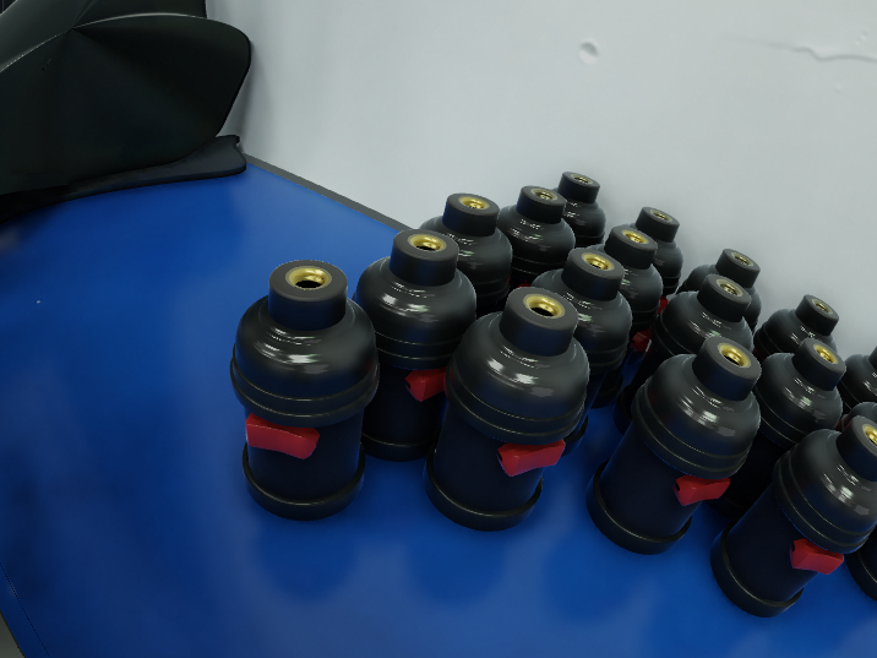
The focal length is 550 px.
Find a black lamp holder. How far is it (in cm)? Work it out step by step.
Location: (495, 466)
Opposite edges: (444, 376), (563, 438)
Apparent size = √((563 - 444)² + (438 - 376)²) = 134 px
Physical size ≈ 3.7 cm
Distance = focal length · physical size / apparent size = 550 · 3.7 / 134 = 15.2 cm
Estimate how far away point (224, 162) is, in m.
0.350
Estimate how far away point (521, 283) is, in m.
0.218
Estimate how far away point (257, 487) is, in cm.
15.5
